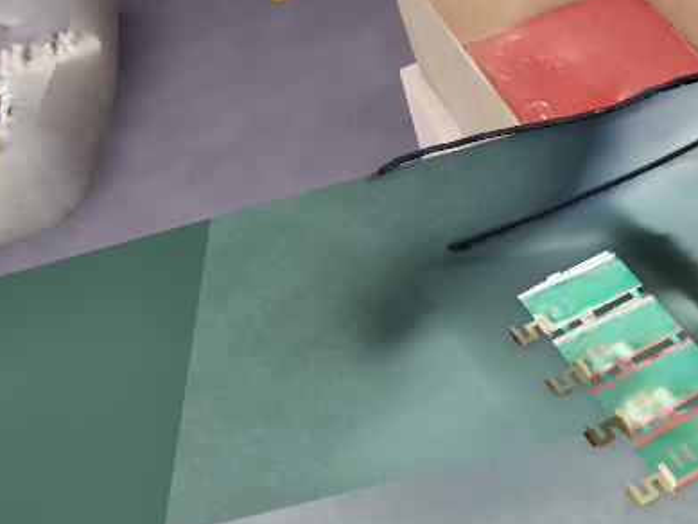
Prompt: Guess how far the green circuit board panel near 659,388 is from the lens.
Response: about 75cm

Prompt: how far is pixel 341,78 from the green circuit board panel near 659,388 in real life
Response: about 164cm

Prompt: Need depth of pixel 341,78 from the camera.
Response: about 232cm

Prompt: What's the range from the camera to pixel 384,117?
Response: about 221cm

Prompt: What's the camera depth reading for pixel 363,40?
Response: about 239cm

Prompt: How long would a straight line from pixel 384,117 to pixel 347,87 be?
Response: about 14cm

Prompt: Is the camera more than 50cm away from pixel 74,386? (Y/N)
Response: Y

